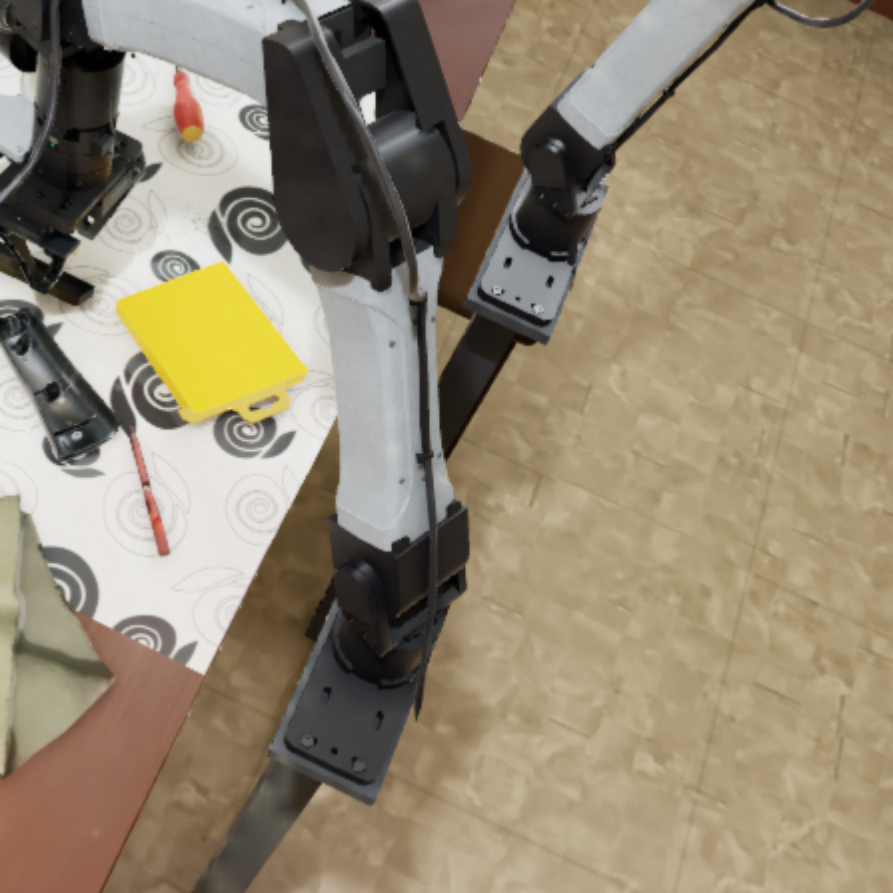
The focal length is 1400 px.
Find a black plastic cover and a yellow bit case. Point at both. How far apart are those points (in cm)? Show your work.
Black plastic cover: at (22, 330), depth ≈ 108.3 cm
Yellow bit case: at (226, 364), depth ≈ 110.2 cm
Gap across the image ≈ 15.9 cm
Depth gap = 110.2 - 108.3 = 1.9 cm
Distance = √(gap across the image² + depth gap²) = √(15.9² + 1.9²) = 16.0 cm
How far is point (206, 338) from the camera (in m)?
1.11
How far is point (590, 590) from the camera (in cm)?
207.8
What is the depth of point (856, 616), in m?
2.16
